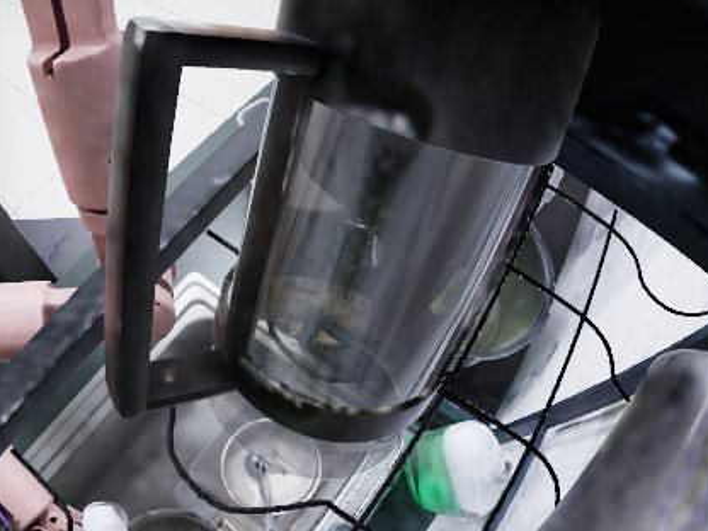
Between the coffee press seen at (336, 363) and the green bottle seen at (428, 463), the one that comes first in depth is the coffee press.
Between the spot at (705, 416) and the spot at (220, 228), the one lying at greater depth is the spot at (220, 228).
From the lens, the spot at (137, 339) is about 84 millimetres away.
The z-distance from the camera to the spot at (610, 96) is 196 millimetres.
From where the picture was taken, the spot at (695, 84) is about 167 millimetres away.
The picture puts the spot at (548, 234) at a depth of 841 millimetres.
The depth at the spot at (625, 441) is 122 millimetres.
